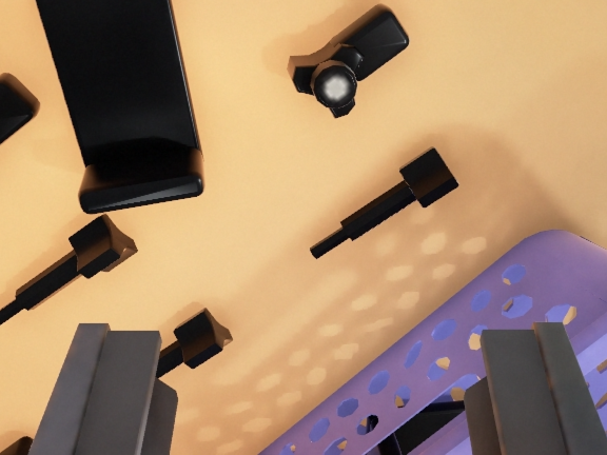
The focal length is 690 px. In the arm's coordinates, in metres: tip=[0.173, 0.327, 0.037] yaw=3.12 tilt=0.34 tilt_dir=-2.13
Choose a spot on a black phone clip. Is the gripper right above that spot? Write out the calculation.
Black phone clip: pixel (152, 104)
Going straight down, the gripper lands at: (262, 140)
Offset right in the image ≈ -0.027 m
Offset up in the image ≈ 0.013 m
Image right, in the arm's axes = (cos(yaw), sin(yaw)) = (cos(3.12), sin(3.12)) = (-1.000, 0.022)
Image up, in the arm's axes = (-sin(yaw), cos(yaw)) = (-0.022, -1.000)
Move = offset right × image right + offset up × image up = -0.027 × (-1.000, 0.022) + 0.013 × (-0.022, -1.000) = (0.027, -0.014) m
Target = tip + move = (0.173, 0.327) + (0.027, -0.014) = (0.200, 0.313) m
Length of the move = √(0.027² + (-0.014)²) = 0.030 m
Lined up (within 0.02 m)? 0.030 ≥ 0.02, so no
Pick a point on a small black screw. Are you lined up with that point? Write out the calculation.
Small black screw: pixel (108, 251)
Going straight down, the gripper lands at: (262, 140)
Offset right in the image ≈ -0.043 m
Offset up in the image ≈ -0.022 m
Image right, in the arm's axes = (cos(yaw), sin(yaw)) = (cos(3.12), sin(3.12)) = (-1.000, 0.022)
Image up, in the arm's axes = (-sin(yaw), cos(yaw)) = (-0.022, -1.000)
Move = offset right × image right + offset up × image up = -0.043 × (-1.000, 0.022) + (-0.022) × (-0.022, -1.000) = (0.043, 0.021) m
Target = tip + move = (0.173, 0.327) + (0.043, 0.021) = (0.216, 0.348) m
Length of the move = √(0.043² + 0.021²) = 0.048 m
Lined up (within 0.02 m)? 0.048 ≥ 0.02, so no
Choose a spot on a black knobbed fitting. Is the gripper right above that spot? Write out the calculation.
Black knobbed fitting: pixel (341, 63)
Going straight down, the gripper lands at: (262, 140)
Offset right in the image ≈ 0.018 m
Offset up in the image ≈ 0.023 m
Image right, in the arm's axes = (cos(yaw), sin(yaw)) = (cos(3.12), sin(3.12)) = (-1.000, 0.022)
Image up, in the arm's axes = (-sin(yaw), cos(yaw)) = (-0.022, -1.000)
Move = offset right × image right + offset up × image up = 0.018 × (-1.000, 0.022) + 0.023 × (-0.022, -1.000) = (-0.019, -0.023) m
Target = tip + move = (0.173, 0.327) + (-0.019, -0.023) = (0.154, 0.304) m
Length of the move = √((-0.019)² + (-0.023)²) = 0.030 m
Lined up (within 0.02 m)? 0.030 ≥ 0.02, so no
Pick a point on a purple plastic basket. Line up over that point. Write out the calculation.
Purple plastic basket: pixel (606, 294)
Going straight down, the gripper lands at: (262, 140)
Offset right in the image ≈ 0.080 m
Offset up in the image ≈ -0.028 m
Image right, in the arm's axes = (cos(yaw), sin(yaw)) = (cos(3.12), sin(3.12)) = (-1.000, 0.022)
Image up, in the arm's axes = (-sin(yaw), cos(yaw)) = (-0.022, -1.000)
Move = offset right × image right + offset up × image up = 0.080 × (-1.000, 0.022) + (-0.028) × (-0.022, -1.000) = (-0.079, 0.030) m
Target = tip + move = (0.173, 0.327) + (-0.079, 0.030) = (0.094, 0.357) m
Length of the move = √((-0.079)² + 0.030²) = 0.085 m
Already lined up (within 0.02 m)? 0.085 ≥ 0.02, so no
